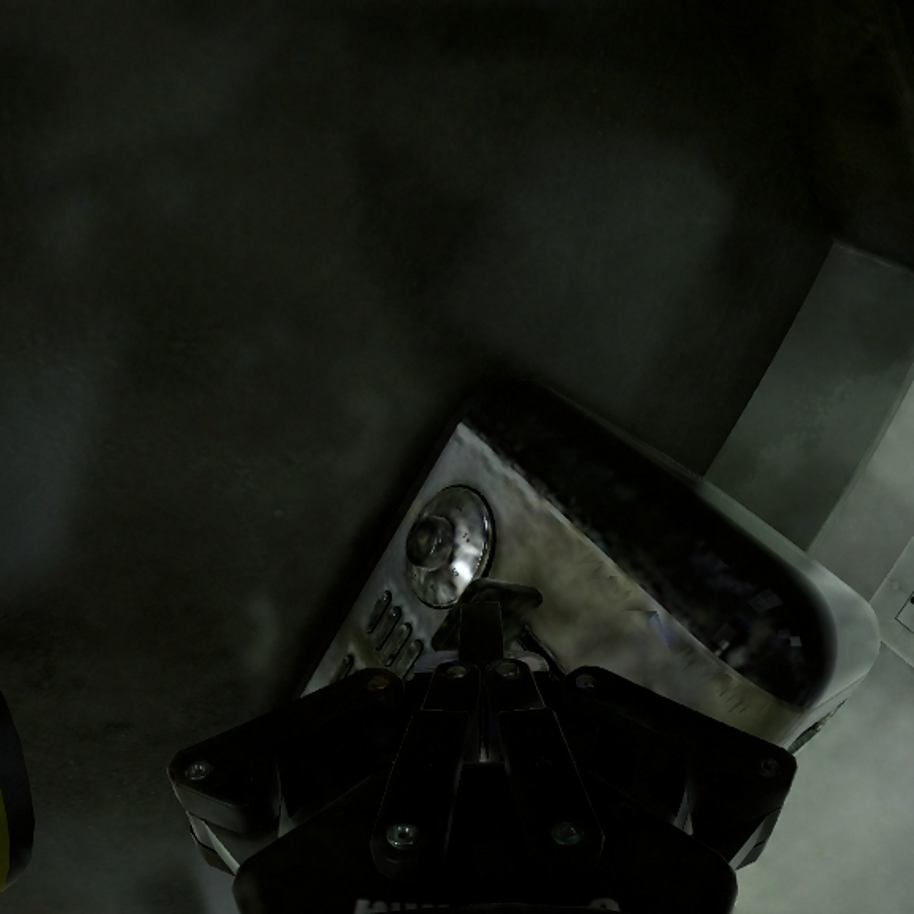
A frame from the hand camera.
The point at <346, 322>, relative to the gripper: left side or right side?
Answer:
left
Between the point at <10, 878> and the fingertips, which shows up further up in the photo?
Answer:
the fingertips
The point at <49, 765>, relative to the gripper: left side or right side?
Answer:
left
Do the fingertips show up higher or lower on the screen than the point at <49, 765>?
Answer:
higher
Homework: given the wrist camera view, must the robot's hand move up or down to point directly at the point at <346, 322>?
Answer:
up
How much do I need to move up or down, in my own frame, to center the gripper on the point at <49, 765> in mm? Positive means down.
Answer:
123
